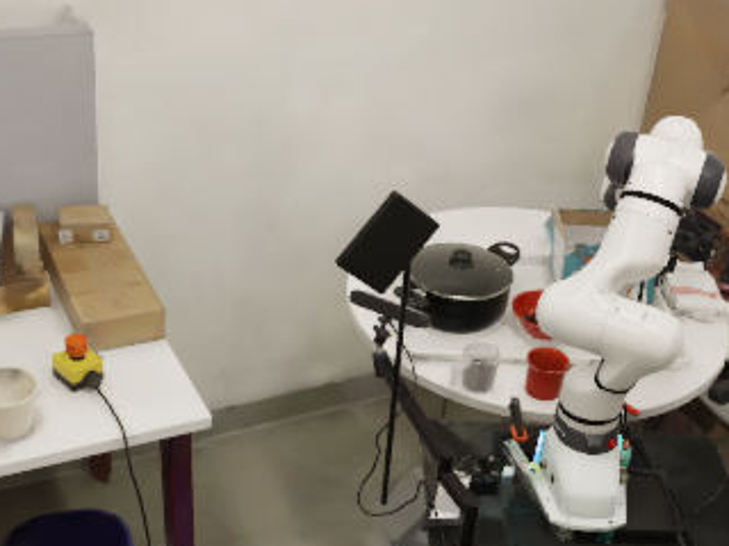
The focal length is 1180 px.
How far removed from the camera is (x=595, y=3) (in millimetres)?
3269

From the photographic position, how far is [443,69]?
315.4 cm

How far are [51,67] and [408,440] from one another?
1.558m

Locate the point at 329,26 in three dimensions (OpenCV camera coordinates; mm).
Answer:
(-88, -617, 2935)

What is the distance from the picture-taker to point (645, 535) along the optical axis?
6.952ft

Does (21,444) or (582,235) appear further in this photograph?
(582,235)

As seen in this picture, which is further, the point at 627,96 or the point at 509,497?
the point at 627,96

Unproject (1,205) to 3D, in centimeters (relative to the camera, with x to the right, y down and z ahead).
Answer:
(-83.3, -15.4, 269.9)

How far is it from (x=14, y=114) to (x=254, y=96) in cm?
60.8

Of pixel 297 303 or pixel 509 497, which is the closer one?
pixel 509 497

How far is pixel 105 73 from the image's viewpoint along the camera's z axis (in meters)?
2.739

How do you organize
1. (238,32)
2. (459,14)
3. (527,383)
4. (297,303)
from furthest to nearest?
(297,303) → (459,14) → (238,32) → (527,383)

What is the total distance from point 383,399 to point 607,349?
1.736 metres

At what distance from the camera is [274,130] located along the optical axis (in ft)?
9.902

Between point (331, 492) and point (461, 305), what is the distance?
3.076ft

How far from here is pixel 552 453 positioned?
212.5 centimetres

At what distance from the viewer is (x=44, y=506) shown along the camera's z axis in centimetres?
315.6

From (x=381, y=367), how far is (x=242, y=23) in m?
1.016

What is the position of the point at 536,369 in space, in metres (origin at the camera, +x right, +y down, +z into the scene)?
(0.356, 0.200, 2.429)

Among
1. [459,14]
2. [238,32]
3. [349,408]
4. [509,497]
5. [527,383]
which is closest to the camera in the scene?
[509,497]

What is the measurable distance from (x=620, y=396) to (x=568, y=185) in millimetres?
1609

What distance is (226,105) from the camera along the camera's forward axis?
2.921 metres

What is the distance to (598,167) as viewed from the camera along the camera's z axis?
3.592 metres
